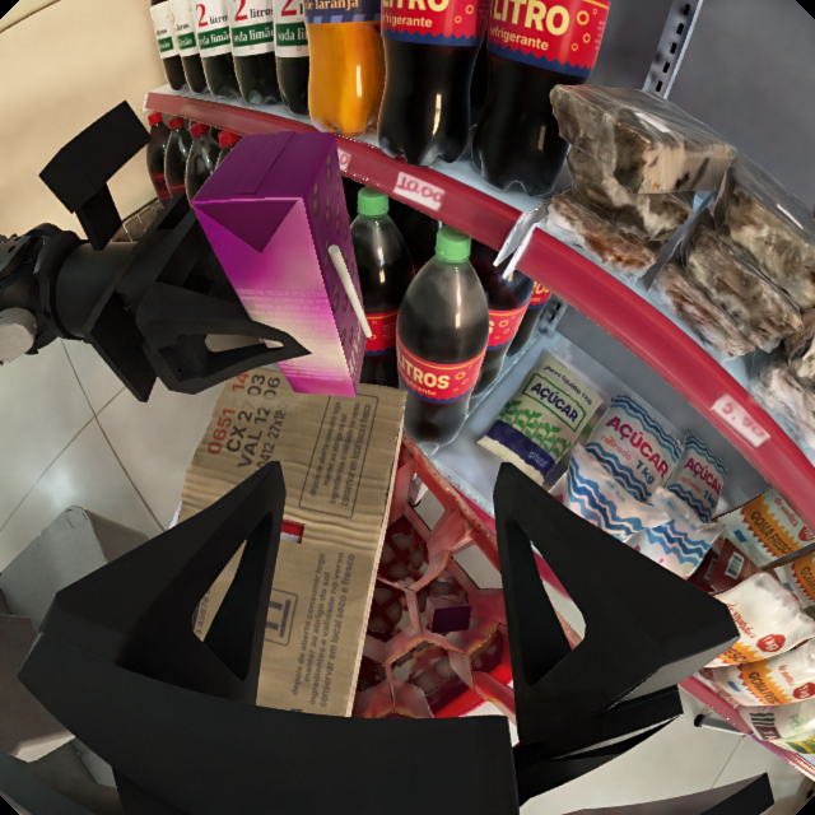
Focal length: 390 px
The gap from the gripper tips to the purple drink pack seen at <273, 218> is around 3.4 inches.
The lateral offset of the cola bottle seen at <434, 334> from the gripper fingertips is 1.3 inches right.
The distance from the camera to the cola bottle seen at <434, 334> is 13.9 inches.
Along the gripper's pointing direction, the wrapped block seen at <585, 116> lies ahead of the fingertips by 5.0 inches.
